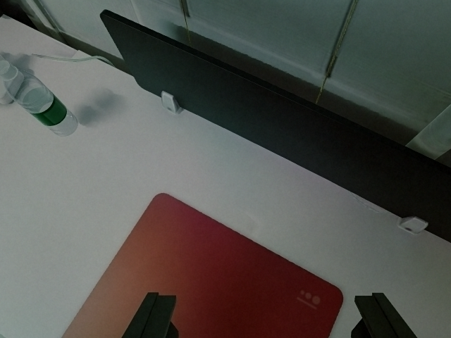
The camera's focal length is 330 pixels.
Question: How far forward, along the gripper's axis, is the point at <271, 104> from the tips of the jaws? I need it in cm. Number only.
Answer: 44.3

Question: In this picture, the point at <388, 162> is left of the gripper or right?
Answer: right

Question: Distance, please: fingertips to the point at <258, 79>. I need it in cm. Number only.
Answer: 43.2

Question: Looking at the wrist feed, should the fingers be moved up or down to point at the point at <271, 104>?
Answer: up

Question: The gripper must shift which way to line up with the point at <271, 104>, left or right?
Answer: right

Question: Along the approach direction, how far must the gripper still advance to reach the point at <388, 162>? I need it in cm. Number only.
Answer: 38.9

